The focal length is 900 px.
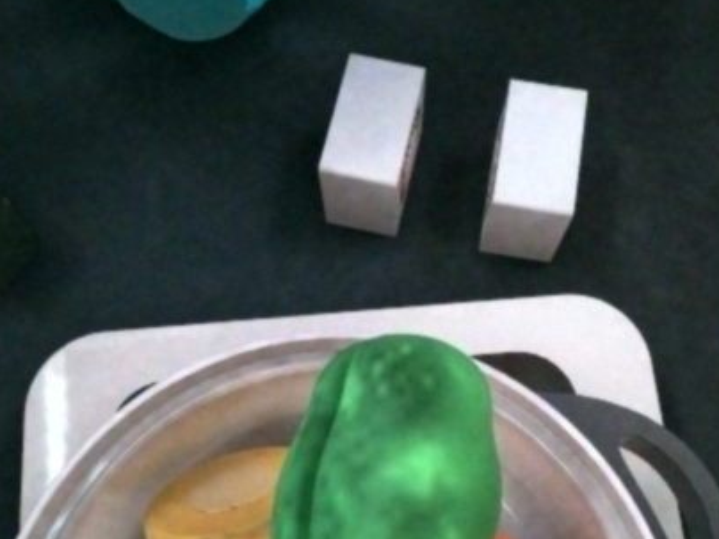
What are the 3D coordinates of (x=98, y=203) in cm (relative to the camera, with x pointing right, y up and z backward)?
(-7.8, 2.0, -27.4)

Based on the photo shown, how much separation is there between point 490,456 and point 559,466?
5.9cm

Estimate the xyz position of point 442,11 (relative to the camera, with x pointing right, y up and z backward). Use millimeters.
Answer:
(27, 84, -294)

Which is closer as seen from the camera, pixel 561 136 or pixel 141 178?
pixel 561 136

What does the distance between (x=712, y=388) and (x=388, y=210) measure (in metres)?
0.104

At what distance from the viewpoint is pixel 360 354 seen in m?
0.113

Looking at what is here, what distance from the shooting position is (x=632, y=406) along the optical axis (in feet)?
0.704

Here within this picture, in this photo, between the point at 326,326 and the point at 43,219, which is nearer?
the point at 326,326

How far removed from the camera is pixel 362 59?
0.245 metres

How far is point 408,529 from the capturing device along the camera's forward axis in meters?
0.098

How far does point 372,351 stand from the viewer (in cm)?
11.2

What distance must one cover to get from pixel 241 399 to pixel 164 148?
12.6cm

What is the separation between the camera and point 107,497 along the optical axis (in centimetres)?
16.8

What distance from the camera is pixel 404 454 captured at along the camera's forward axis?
0.334 ft

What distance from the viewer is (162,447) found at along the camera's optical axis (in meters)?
0.175

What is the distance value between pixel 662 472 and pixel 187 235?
15.5 cm
